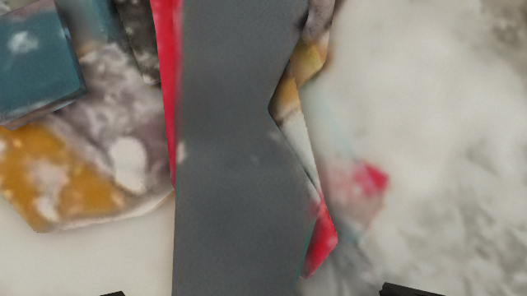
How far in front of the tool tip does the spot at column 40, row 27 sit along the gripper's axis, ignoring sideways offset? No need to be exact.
0.05m.
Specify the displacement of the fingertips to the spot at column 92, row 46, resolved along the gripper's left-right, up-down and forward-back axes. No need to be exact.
Left by 0.06m; up by 0.08m; forward by 0.05m.
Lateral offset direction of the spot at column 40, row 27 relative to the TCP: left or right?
Left.
